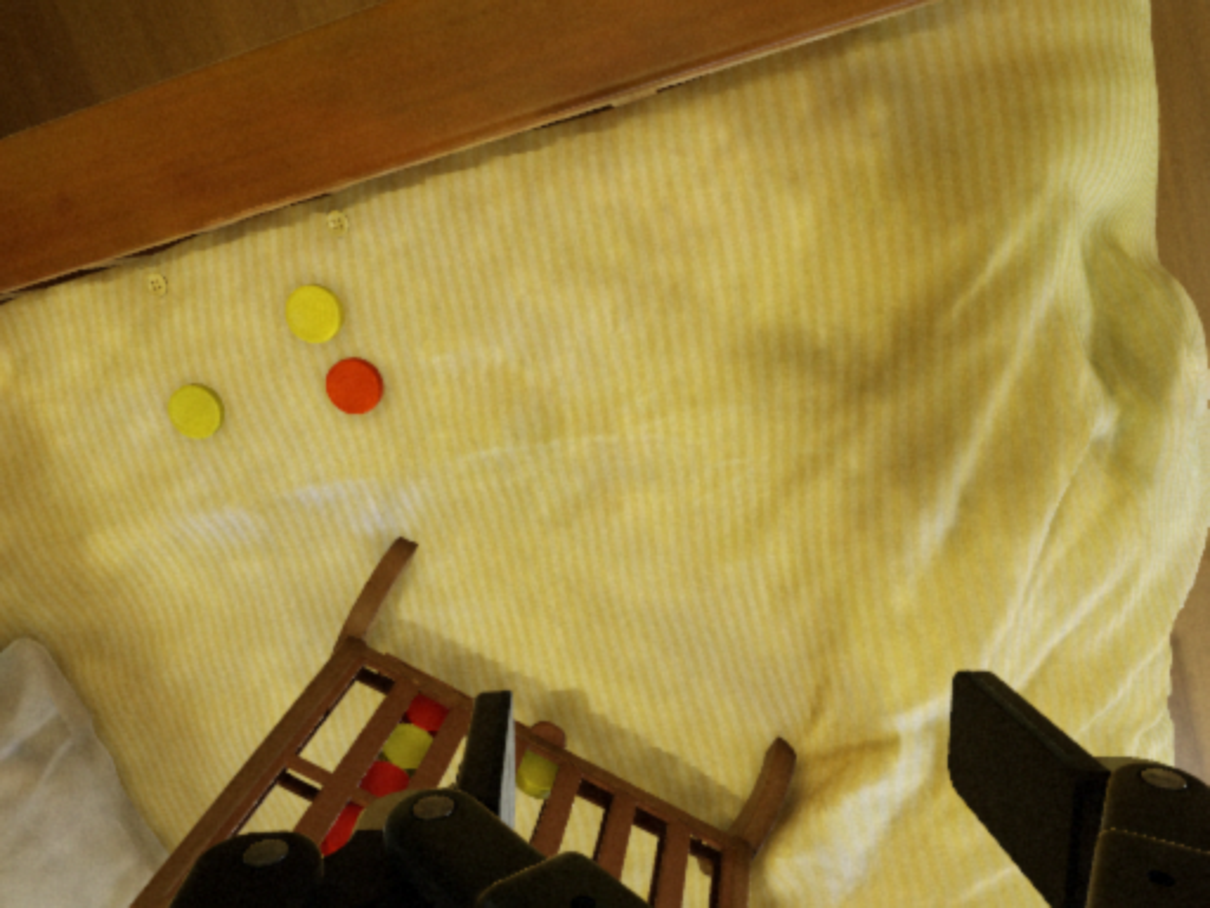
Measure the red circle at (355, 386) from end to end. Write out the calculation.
True span ≈ 3.2 cm
Opposite edges: (333, 364), (375, 406)
Span in the image = √((375 - 333)² + (406 - 364)²) = 59 px
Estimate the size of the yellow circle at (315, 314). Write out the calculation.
True span ≈ 3.2 cm
Opposite edges: (315, 283), (315, 342)
Span in the image = 342 - 283 = 59 px
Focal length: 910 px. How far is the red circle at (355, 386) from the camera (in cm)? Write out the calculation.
Depth = focal length · true span / span in the image = 910 · 3.2 / 59 = 49.4 cm
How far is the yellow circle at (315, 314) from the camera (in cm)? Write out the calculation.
Depth = focal length · true span / span in the image = 910 · 3.2 / 59 = 49.4 cm
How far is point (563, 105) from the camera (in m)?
0.356
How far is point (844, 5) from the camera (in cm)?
33.1
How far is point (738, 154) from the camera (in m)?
0.451
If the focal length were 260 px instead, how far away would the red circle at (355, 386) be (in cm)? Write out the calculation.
Depth = focal length · true span / span in the image = 260 · 3.2 / 59 = 14.1 cm
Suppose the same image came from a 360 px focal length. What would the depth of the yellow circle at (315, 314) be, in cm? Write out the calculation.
Depth = focal length · true span / span in the image = 360 · 3.2 / 59 = 19.5 cm
